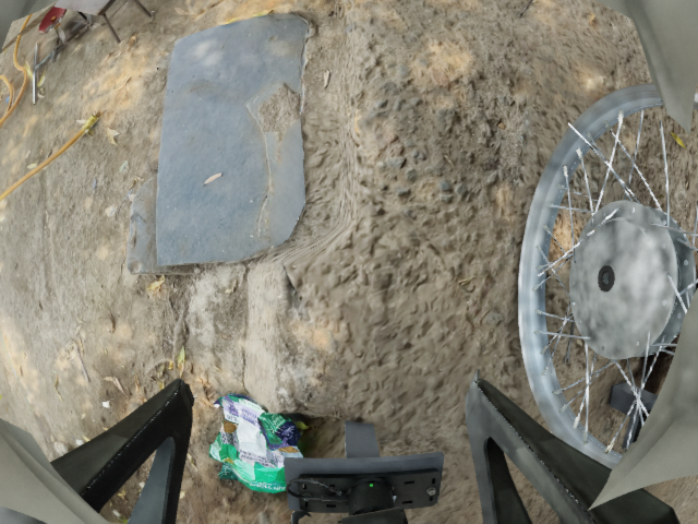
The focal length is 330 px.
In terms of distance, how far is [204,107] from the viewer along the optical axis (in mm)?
672

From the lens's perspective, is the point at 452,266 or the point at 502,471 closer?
the point at 502,471

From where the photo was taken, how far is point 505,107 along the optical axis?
22.17 inches

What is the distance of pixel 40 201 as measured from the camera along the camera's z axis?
29.71 inches

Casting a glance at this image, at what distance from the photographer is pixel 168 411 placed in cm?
7.9

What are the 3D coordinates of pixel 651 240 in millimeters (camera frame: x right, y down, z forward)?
(333, -23, 258)

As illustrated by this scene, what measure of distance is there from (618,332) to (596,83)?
643mm

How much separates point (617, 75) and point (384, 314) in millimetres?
861

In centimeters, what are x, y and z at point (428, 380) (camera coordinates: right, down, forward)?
(14.2, 21.2, 55.9)

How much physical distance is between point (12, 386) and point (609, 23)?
235.6cm

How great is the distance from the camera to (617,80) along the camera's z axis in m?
0.568

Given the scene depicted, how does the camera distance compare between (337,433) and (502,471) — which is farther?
(337,433)

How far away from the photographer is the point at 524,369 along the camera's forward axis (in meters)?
0.565

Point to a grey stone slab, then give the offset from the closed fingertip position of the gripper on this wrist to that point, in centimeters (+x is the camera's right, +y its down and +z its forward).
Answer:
(204, 218), offset (-30.4, -13.6, 56.5)

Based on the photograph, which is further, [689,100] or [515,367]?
[515,367]

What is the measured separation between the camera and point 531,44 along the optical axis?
1.823 ft

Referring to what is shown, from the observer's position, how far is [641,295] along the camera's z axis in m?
0.263

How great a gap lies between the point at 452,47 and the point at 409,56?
99mm
